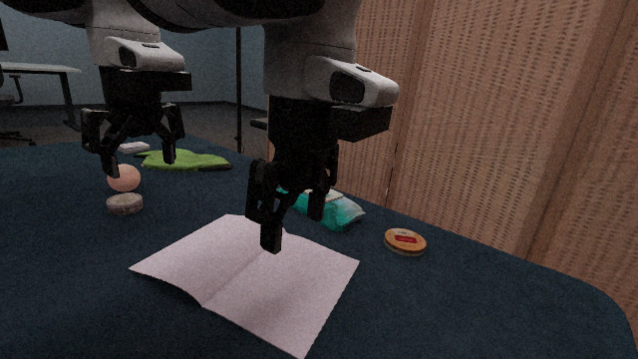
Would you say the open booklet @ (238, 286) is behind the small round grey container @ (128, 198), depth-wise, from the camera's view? No
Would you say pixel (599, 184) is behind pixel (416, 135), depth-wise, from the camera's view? No
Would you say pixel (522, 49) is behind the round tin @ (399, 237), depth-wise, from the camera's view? Yes
